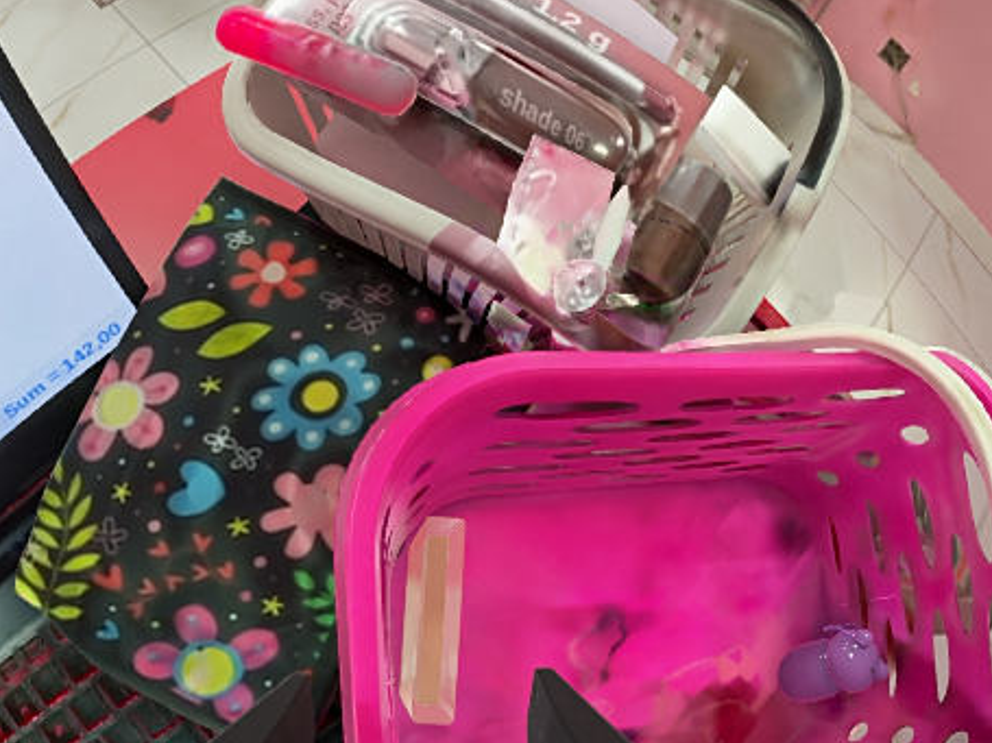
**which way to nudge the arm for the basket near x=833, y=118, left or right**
right

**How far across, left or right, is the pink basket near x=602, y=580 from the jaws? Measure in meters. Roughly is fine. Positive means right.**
0.07

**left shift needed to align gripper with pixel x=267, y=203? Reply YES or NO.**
YES

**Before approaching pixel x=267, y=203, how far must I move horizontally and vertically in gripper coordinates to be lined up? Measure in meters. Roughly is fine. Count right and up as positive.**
[-0.07, 0.08]

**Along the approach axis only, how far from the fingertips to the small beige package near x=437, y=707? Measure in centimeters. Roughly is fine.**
5

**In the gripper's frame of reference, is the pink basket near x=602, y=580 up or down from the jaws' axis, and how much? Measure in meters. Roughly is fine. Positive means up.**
-0.07

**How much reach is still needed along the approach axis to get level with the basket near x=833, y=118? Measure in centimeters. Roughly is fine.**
11

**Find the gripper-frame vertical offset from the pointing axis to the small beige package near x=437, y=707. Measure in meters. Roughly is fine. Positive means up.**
-0.05

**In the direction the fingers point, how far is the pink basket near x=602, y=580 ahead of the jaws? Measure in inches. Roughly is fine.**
6

